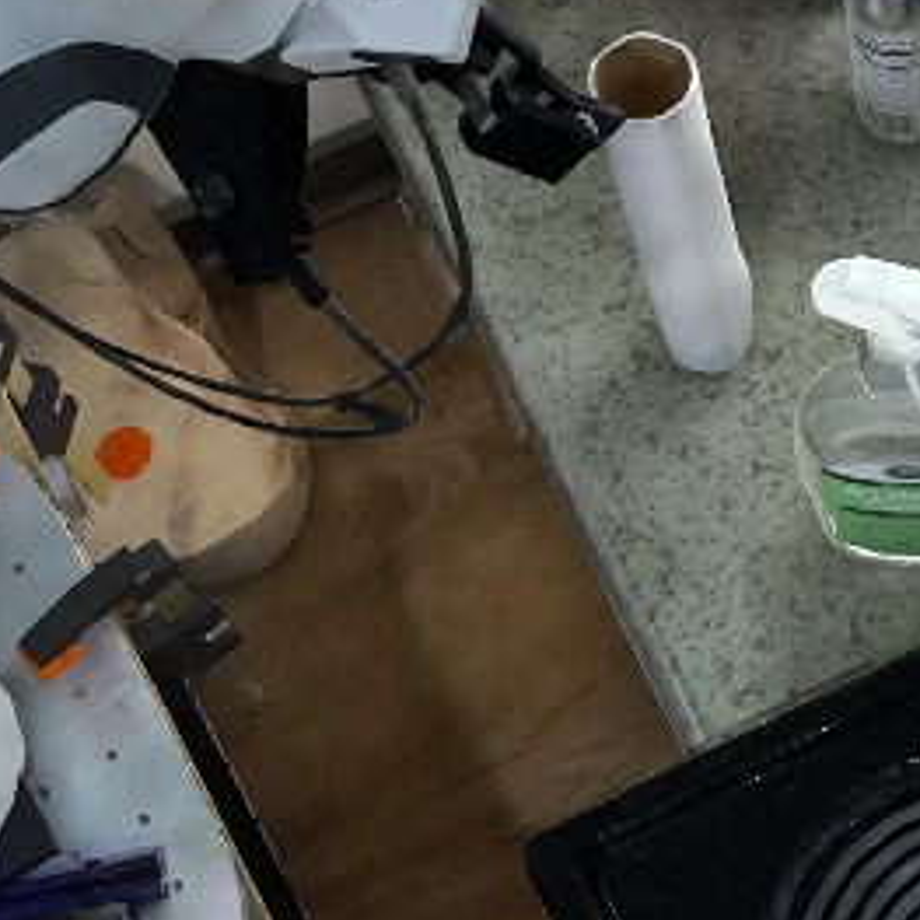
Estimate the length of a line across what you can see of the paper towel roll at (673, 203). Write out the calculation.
Physical size: about 4.8 cm
Endpoints: (626, 217), (723, 189)
Size in the image = sqrt((723 - 626)^2 + (217 - 189)^2) = 101 px
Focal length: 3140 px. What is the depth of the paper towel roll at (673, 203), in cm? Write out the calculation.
Distance from the camera = focal length * physical size / size in the image = 3140 * 4.8 / 101 = 149.2 cm
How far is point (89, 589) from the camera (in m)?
1.648
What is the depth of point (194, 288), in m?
2.459
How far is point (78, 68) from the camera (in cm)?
109.9
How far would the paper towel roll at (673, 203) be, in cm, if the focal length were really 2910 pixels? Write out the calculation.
Distance from the camera = focal length * physical size / size in the image = 2910 * 4.8 / 101 = 138.3 cm
